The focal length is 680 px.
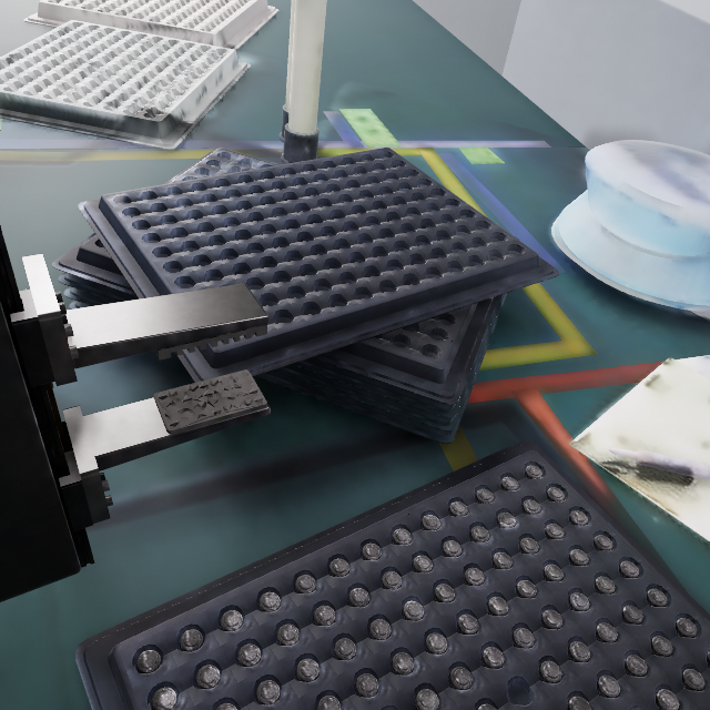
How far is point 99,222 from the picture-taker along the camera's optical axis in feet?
1.564

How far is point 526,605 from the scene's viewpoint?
13.19 inches

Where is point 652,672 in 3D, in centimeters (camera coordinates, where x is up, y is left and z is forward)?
(-14.7, -13.8, 31.6)

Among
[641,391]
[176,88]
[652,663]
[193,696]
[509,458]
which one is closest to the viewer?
[193,696]

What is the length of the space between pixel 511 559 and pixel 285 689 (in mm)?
134

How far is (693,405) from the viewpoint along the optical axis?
1.571ft

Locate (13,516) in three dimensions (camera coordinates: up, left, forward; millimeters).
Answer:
(-52, 111, 222)

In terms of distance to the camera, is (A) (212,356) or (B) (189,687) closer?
(B) (189,687)

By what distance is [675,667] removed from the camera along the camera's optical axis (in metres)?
0.320

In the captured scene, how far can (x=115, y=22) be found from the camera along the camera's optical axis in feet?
3.005

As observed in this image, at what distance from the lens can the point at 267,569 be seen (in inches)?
13.51

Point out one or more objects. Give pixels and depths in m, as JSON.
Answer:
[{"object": "white tray", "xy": [80, 93], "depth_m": 0.722}]

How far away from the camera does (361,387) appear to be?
0.420 metres

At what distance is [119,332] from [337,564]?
0.177 m

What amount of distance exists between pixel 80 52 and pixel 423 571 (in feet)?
2.444

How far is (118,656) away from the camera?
0.293 meters

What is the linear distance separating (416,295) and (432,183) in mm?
162

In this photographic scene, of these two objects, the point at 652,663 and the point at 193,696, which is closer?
the point at 193,696
